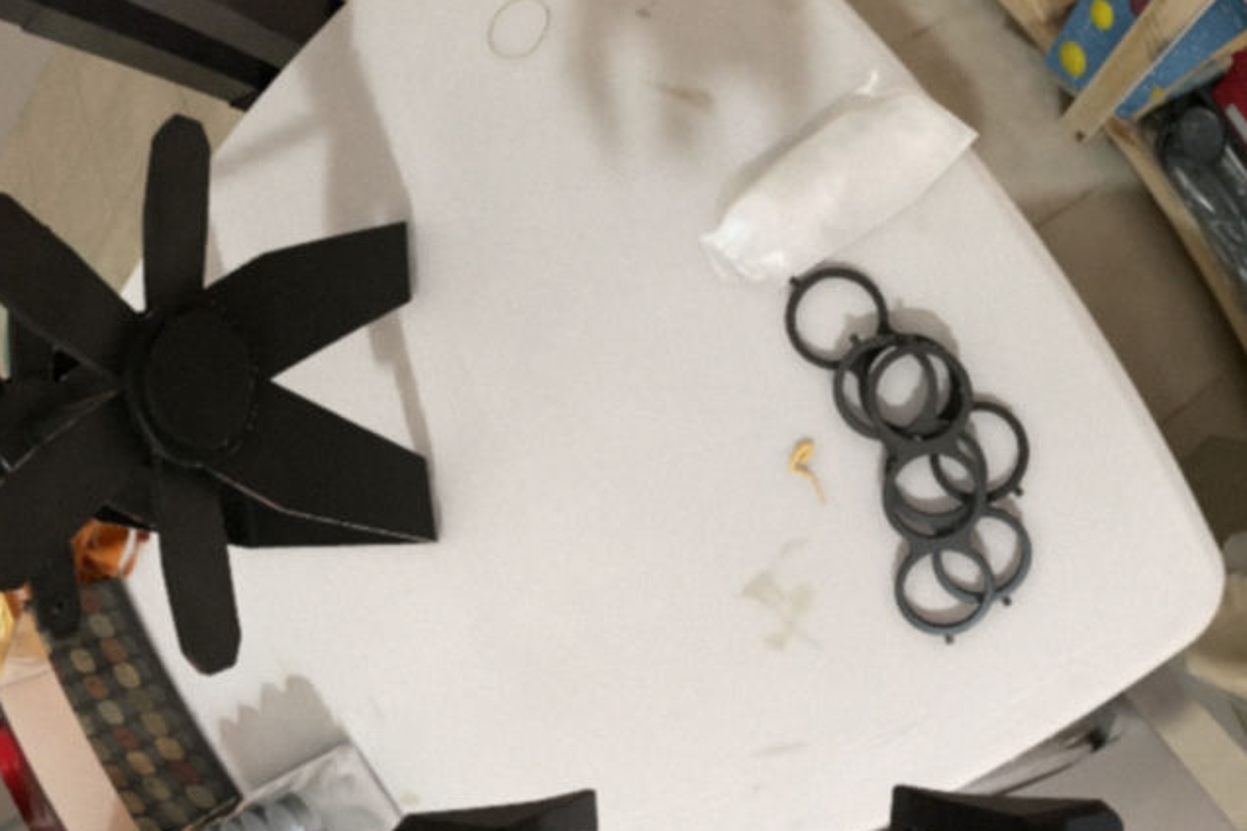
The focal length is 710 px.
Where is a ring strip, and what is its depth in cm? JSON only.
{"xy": [922, 449], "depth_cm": 35.3}
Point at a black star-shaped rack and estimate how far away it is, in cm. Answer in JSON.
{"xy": [75, 436], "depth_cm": 19.1}
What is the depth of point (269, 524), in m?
0.47
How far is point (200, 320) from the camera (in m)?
0.24
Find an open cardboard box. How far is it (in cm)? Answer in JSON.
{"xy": [63, 724], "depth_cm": 53.7}
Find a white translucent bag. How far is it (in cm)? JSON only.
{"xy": [877, 132], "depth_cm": 34.1}
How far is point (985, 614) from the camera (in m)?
0.36
